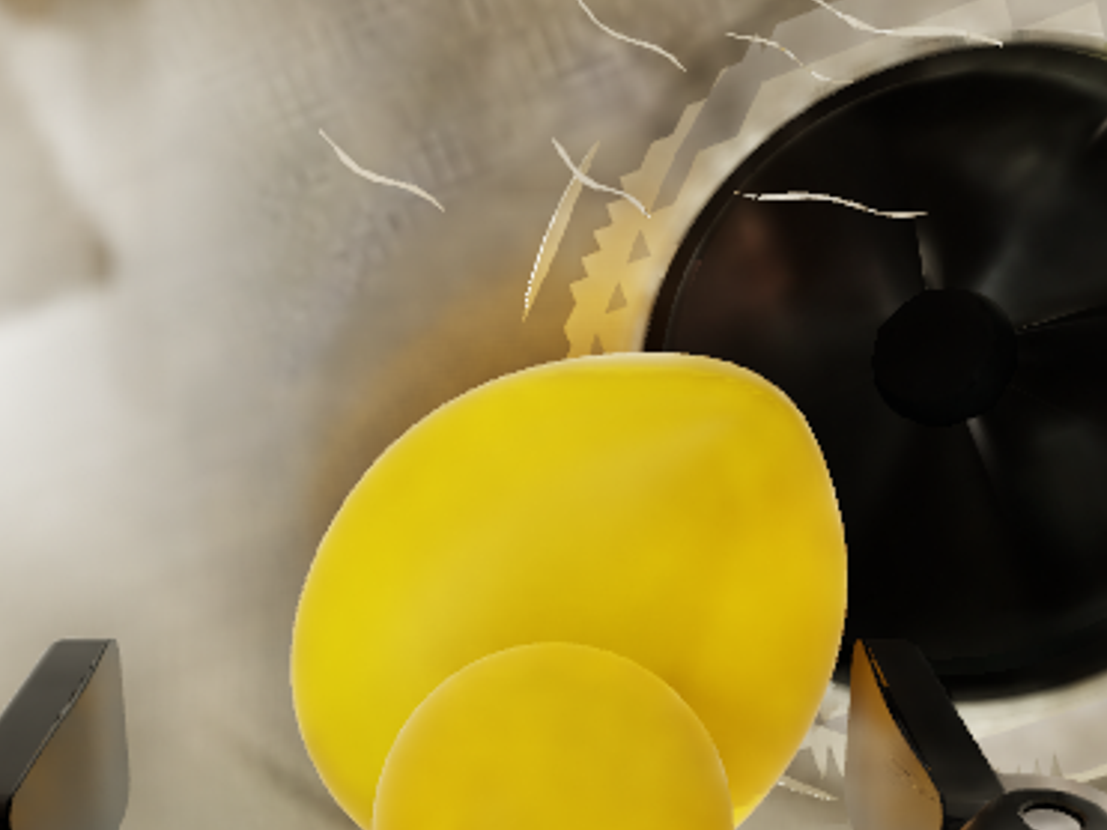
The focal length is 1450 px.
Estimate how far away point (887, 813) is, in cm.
14.8
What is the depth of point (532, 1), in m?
0.165
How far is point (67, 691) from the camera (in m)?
0.149
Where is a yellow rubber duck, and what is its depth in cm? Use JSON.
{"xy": [589, 679], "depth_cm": 13.8}
